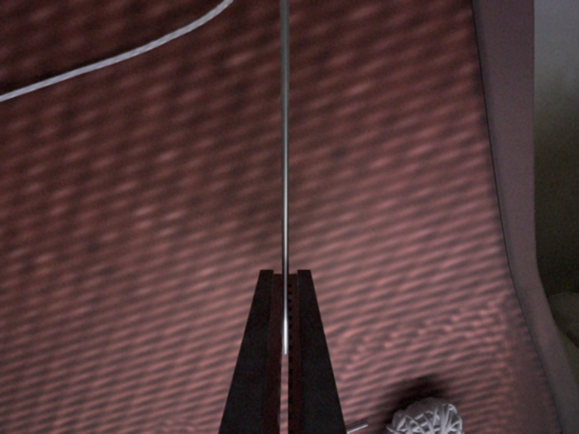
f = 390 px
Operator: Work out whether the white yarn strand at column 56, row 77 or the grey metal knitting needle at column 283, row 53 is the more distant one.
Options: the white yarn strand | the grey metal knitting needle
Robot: the white yarn strand
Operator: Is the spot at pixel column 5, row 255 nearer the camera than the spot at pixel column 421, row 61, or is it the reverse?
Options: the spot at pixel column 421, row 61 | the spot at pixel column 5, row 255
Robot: the spot at pixel column 421, row 61
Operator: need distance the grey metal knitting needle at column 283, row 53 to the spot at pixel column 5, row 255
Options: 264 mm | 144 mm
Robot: 144 mm
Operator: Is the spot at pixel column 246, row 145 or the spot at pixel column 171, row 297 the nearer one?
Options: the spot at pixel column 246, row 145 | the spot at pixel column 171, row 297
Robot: the spot at pixel column 246, row 145
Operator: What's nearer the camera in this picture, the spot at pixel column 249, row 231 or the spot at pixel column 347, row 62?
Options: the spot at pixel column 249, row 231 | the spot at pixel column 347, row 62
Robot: the spot at pixel column 347, row 62
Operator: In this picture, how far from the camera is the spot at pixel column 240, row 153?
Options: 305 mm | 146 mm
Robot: 146 mm
